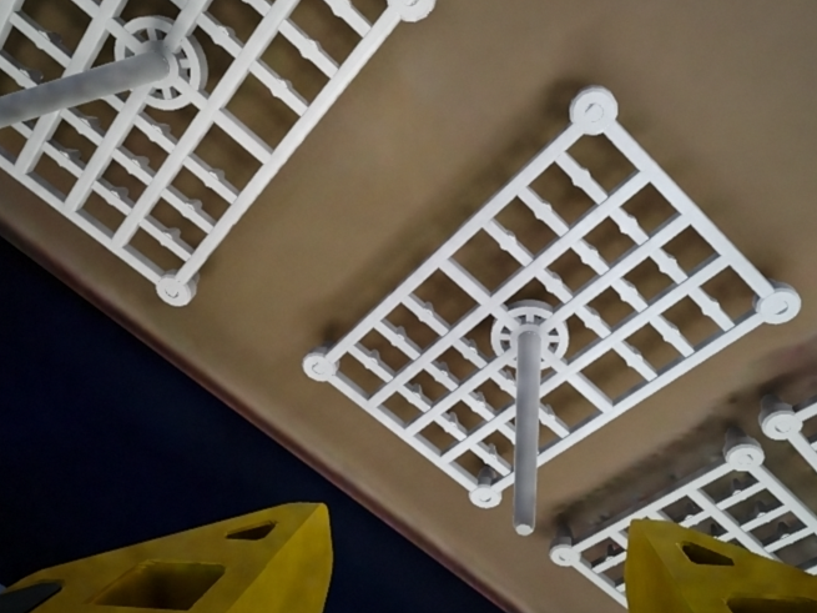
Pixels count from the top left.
<question>The gripper must shift which way to line up with the point at (x=742, y=538), left or right?</question>
<answer>Right.</answer>
<question>gripper-frame offset to the point at (x=488, y=569)?</question>
<answer>Right by 0.3 cm / down by 9.0 cm / forward by 7.5 cm.</answer>
<question>How far is the point at (x=358, y=526) from my fingertips?</question>
<answer>12.1 cm.</answer>
<question>To center the gripper's aim on the point at (x=742, y=538), which vertical direction in the camera picture?</question>
<answer>Down.</answer>
